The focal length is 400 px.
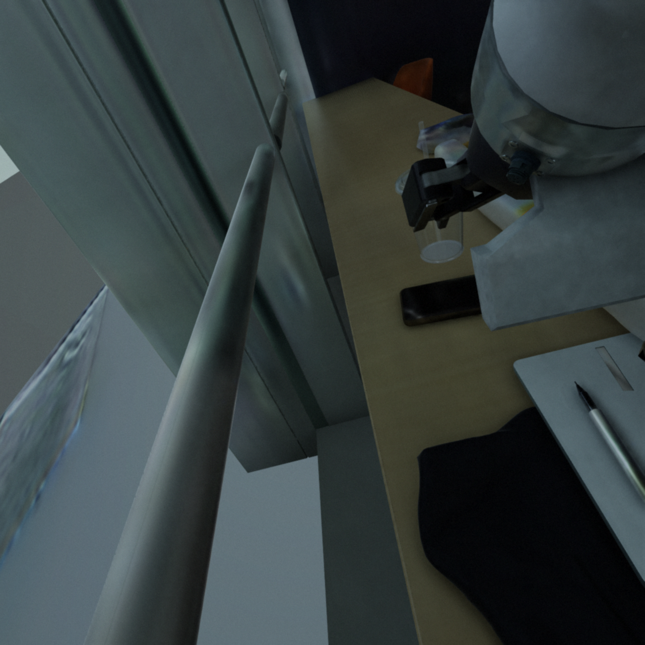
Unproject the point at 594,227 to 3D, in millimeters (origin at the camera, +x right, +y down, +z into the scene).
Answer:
(117, -41, 170)

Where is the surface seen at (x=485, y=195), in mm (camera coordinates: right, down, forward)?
(110, -86, 269)

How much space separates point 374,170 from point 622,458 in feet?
2.928

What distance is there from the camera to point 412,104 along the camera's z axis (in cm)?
148.3

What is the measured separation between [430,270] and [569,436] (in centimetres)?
31.8

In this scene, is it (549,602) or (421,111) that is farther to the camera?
(421,111)

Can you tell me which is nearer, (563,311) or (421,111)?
(563,311)

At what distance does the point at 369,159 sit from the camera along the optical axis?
1101 millimetres

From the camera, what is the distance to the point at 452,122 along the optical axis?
1.063 metres

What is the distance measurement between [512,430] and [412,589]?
14.2 centimetres

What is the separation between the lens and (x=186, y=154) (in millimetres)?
799

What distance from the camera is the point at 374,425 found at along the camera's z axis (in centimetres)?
39.5

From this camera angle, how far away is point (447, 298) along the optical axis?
50.1 centimetres

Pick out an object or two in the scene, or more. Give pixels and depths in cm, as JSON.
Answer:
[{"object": "silver pen", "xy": [622, 454], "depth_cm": 27.5}, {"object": "phone", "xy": [426, 299], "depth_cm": 51.3}]

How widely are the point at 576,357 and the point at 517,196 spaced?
0.211 metres

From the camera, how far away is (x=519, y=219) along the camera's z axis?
0.187 m

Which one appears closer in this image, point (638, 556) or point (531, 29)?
point (531, 29)

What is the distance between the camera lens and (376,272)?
0.623 meters
